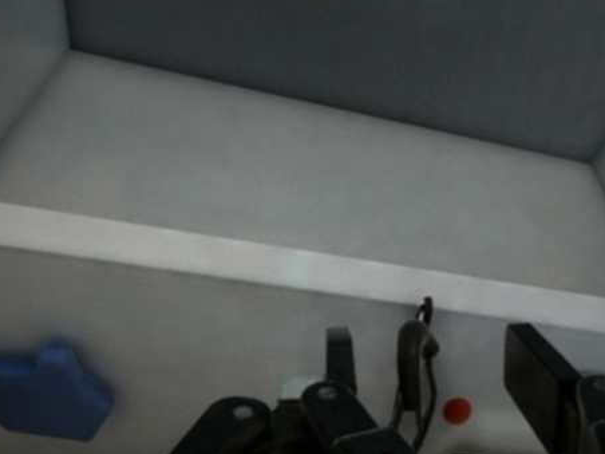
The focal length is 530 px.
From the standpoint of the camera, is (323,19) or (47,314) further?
(323,19)

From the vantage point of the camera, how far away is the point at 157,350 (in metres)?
0.20

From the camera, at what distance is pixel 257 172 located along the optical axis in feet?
1.25

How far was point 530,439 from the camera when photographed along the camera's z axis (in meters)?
0.26

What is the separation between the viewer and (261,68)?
43.5 cm

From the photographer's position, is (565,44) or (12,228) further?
(565,44)

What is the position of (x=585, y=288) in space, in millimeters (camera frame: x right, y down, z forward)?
(204, 44, 371)

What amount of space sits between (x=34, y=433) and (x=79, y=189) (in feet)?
0.49

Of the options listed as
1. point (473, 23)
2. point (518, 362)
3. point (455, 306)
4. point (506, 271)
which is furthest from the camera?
point (473, 23)

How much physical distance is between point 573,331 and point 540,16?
292mm

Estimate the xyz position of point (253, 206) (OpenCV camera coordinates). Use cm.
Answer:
(-3.2, -1.3, 35.7)

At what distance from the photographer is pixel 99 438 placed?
26.9 cm

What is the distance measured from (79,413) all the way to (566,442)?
188 millimetres

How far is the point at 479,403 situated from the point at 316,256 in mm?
112

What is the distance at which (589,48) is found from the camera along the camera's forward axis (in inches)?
15.95

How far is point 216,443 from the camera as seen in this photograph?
0.328 ft

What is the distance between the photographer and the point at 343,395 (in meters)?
0.11
